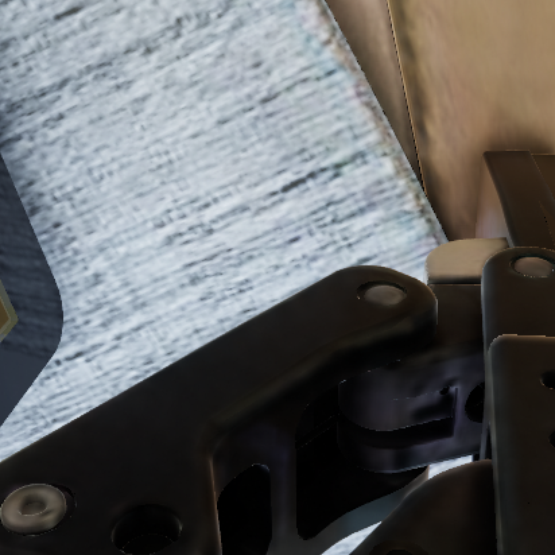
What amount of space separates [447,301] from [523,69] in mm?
48

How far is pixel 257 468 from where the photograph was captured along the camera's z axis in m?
0.110

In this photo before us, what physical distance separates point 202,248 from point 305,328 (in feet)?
0.200

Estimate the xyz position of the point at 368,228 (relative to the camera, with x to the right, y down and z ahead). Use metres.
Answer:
(0.014, -0.008, 0.170)

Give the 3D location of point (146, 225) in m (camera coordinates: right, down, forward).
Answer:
(-0.021, -0.008, 0.172)

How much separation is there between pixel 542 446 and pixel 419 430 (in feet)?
0.124

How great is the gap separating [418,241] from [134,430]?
0.268 ft

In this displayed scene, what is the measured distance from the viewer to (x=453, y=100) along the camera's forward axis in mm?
162

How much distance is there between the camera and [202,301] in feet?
0.584

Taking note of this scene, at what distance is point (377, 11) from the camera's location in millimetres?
158

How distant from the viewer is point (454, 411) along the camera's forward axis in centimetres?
12.5

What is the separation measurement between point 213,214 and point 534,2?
2.28 inches

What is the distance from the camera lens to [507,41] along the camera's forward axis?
158 mm

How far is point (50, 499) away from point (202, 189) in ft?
0.272

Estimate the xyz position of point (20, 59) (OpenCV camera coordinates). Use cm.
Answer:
(-3.8, -3.2, 15.9)

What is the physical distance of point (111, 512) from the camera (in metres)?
0.090

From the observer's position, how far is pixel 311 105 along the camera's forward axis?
0.161 m

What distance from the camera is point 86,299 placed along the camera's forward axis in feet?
0.586
